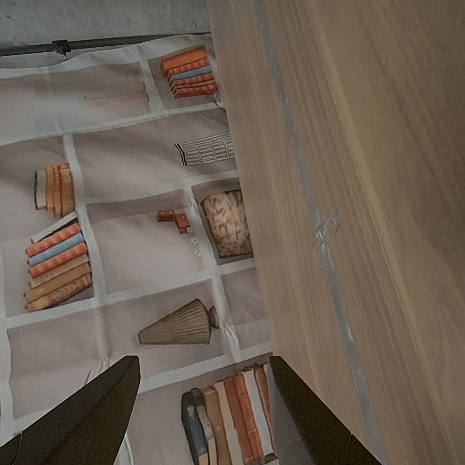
Q1. How far does the arm still need to advance before the fingertips are even with pixel [290, 208]?
[a] 49.4 cm
[b] 22.9 cm
[c] 33.6 cm
[d] 72.5 cm
A1. [b] 22.9 cm

Q2. For the next grasp on pixel [345, 185], shift left or shift right?
[a] right
[b] left
A2. [a] right

Q3. distance from fingertips to pixel [374, 188]?
[a] 40.2 cm
[b] 24.5 cm
[c] 15.0 cm
A3. [c] 15.0 cm

Q4. In this wrist-cam shot, should you move up or down to point straight at pixel [290, 208]?
[a] up
[b] down
A4. [a] up

Q5. Does the TCP fall short of pixel [345, 185] after 20 cm along its heading?
[a] No
[b] Yes
A5. [a] No

